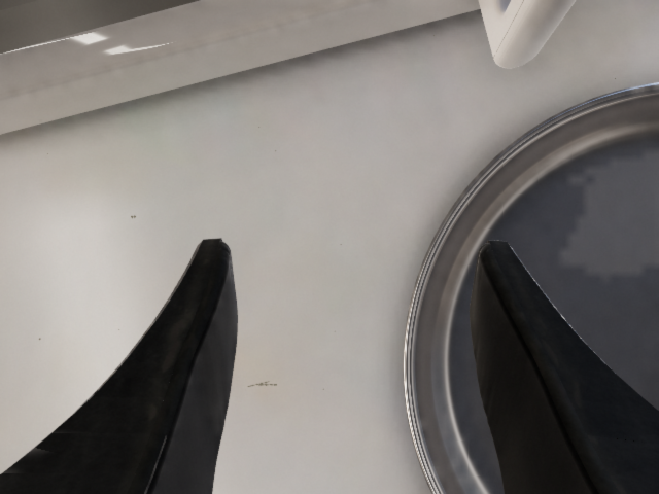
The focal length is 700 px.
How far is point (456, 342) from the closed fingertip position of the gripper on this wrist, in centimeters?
19.8

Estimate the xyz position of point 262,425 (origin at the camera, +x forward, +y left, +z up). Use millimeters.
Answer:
(332, 32, -85)

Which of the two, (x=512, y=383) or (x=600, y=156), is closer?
(x=512, y=383)

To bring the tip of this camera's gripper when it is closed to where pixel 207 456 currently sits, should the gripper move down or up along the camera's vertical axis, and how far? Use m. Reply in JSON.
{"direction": "down", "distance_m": 0.029}

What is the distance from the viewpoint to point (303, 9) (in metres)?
0.272

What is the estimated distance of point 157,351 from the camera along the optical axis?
0.106 meters

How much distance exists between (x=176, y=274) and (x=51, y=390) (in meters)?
0.083

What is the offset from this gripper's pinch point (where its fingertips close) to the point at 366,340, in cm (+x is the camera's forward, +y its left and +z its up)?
(19.2, -1.2, -3.8)

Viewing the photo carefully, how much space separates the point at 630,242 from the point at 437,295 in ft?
0.307

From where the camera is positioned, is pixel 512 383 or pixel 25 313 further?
pixel 25 313

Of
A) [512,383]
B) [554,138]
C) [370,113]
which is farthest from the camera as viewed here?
[370,113]

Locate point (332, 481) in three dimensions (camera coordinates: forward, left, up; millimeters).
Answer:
(328, -1, -111)

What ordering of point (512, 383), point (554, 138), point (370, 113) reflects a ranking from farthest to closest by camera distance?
point (370, 113) → point (554, 138) → point (512, 383)

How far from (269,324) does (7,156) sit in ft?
0.510

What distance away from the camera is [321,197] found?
335mm

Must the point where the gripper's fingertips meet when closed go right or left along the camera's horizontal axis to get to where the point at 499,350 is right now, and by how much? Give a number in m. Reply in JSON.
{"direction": "right", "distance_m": 0.024}

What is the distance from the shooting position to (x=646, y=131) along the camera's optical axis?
0.321 metres

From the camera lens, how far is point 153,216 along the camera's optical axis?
340 millimetres

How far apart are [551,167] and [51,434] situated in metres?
0.279

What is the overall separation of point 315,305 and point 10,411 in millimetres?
158

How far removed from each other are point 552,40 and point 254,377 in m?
0.214

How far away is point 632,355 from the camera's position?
32.0 centimetres

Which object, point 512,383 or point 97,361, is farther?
point 97,361

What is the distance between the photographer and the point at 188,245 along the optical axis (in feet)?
1.109

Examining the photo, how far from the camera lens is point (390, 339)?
0.329 meters

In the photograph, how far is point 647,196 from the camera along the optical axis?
32.3 cm

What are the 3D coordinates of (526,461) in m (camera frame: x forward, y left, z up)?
(0.109, -0.031, -0.034)
